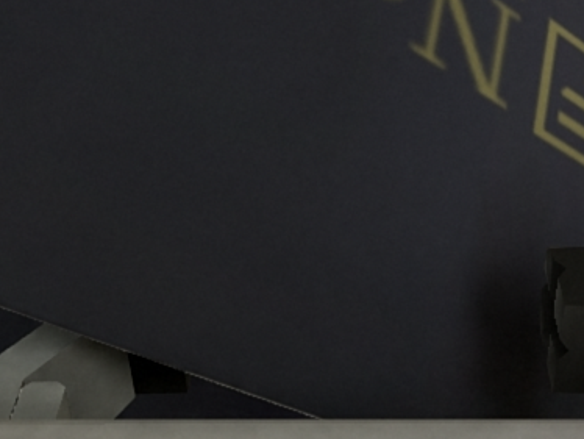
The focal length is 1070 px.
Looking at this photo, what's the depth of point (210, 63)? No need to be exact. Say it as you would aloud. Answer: Sixteen centimetres.
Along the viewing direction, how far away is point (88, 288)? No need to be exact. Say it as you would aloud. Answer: Fourteen centimetres.
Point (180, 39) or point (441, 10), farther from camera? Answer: Point (441, 10).
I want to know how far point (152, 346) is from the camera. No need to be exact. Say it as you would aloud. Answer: Fifteen centimetres.
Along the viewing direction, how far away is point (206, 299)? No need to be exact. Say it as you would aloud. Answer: Sixteen centimetres.
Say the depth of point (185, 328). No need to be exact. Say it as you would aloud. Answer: Fifteen centimetres.
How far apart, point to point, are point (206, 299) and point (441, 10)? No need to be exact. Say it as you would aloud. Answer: Seven centimetres.
